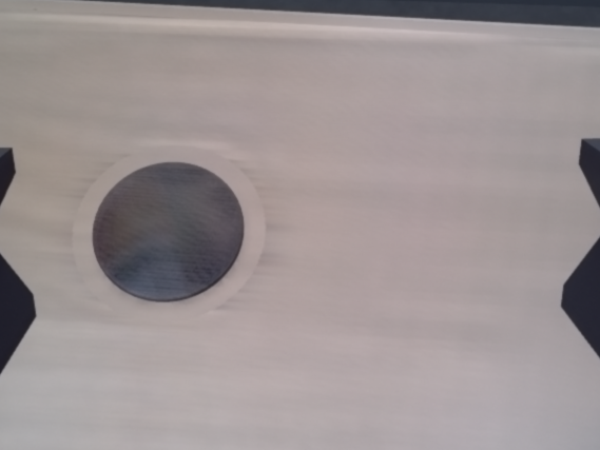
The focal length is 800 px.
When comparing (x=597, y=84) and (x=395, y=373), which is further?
(x=597, y=84)

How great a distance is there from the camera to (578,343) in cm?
23.2

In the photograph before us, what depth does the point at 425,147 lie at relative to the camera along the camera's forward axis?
0.850ft

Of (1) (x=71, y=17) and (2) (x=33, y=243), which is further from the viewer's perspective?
(1) (x=71, y=17)

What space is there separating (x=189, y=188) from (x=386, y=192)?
0.204ft

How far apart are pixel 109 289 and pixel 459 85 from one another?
0.432 feet

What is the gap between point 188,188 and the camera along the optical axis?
25.2cm

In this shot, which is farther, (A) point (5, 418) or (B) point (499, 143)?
(B) point (499, 143)

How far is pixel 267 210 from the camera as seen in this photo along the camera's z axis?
250mm

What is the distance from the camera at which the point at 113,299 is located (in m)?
0.239

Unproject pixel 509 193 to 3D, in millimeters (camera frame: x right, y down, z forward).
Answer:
(66, -10, 252)

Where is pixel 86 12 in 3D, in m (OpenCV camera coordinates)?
(-0.075, -0.075, 0.283)

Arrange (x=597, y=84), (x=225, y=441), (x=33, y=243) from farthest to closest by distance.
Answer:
(x=597, y=84)
(x=33, y=243)
(x=225, y=441)

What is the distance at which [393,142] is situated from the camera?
0.852 ft

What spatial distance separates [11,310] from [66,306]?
15.3 centimetres

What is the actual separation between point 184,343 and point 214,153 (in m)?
0.064

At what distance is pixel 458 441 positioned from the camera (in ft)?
0.725

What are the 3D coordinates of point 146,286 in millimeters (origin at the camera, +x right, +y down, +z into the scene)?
(-46, 18, 238)

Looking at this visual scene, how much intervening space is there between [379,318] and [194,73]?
0.344ft

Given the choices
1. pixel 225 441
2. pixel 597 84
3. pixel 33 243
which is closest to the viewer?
pixel 225 441

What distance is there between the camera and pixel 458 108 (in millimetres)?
265

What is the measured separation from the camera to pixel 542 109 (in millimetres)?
264
